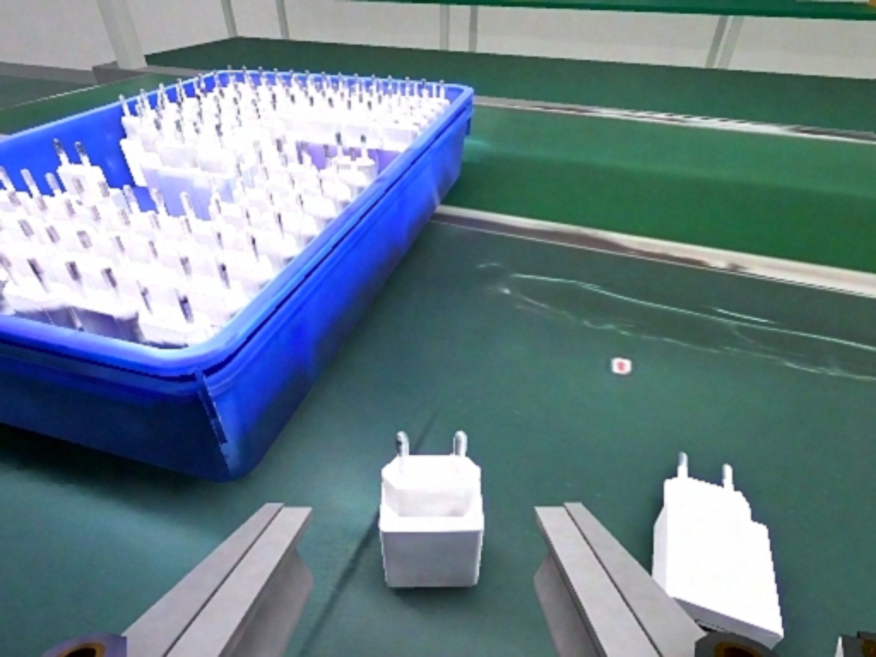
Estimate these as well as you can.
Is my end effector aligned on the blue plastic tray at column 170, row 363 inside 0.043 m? no
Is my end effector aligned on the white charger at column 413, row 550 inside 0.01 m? no
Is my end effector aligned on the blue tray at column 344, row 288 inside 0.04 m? no
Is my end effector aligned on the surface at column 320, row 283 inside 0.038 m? no
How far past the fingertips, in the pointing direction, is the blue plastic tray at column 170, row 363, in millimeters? Estimated 53 mm.
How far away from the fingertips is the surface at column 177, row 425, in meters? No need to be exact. Estimated at 0.14 m.
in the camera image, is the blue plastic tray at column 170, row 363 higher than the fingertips Yes.
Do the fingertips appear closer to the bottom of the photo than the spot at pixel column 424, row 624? No.
